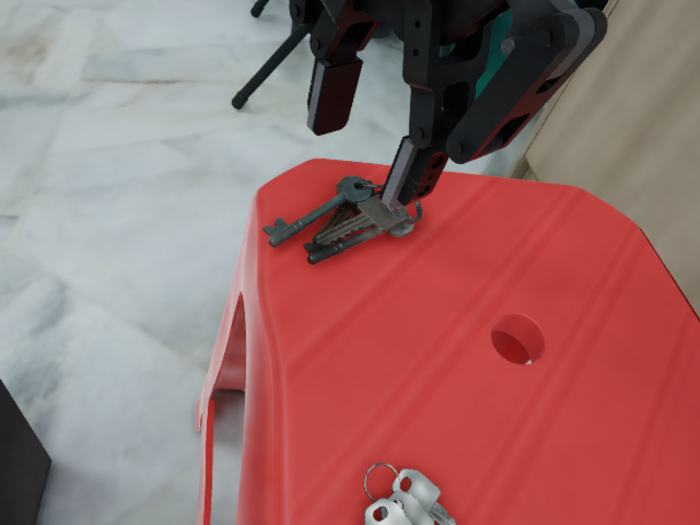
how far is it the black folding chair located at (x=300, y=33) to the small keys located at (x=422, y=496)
932 millimeters.
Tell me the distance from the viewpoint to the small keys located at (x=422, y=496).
208 millimeters.
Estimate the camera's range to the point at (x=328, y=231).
283 millimeters.
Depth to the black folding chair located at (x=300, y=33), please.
962 millimeters.
